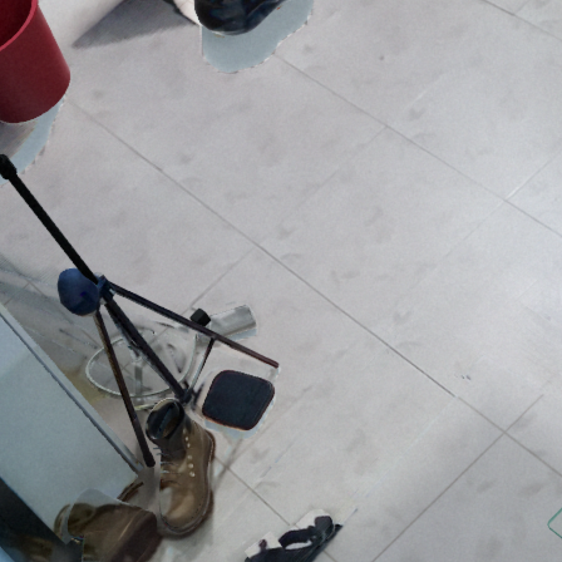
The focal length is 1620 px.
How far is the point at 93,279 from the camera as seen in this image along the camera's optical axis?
3462mm

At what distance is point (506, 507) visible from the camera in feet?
10.85

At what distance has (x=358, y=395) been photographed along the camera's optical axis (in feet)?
11.91

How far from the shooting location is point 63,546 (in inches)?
145.09

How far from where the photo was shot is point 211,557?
138.25 inches

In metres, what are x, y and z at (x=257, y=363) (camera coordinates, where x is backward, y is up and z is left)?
(-3.800, -0.192, 0.054)

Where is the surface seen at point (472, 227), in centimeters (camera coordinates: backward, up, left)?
(-380.6, 12.6, -45.0)

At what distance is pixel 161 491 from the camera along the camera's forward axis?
3596 mm

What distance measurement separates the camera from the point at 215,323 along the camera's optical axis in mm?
3894

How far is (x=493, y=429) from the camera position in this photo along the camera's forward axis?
3436mm

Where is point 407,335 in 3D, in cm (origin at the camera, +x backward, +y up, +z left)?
(-368.2, -12.4, -28.7)

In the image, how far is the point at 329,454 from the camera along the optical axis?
3.56 metres
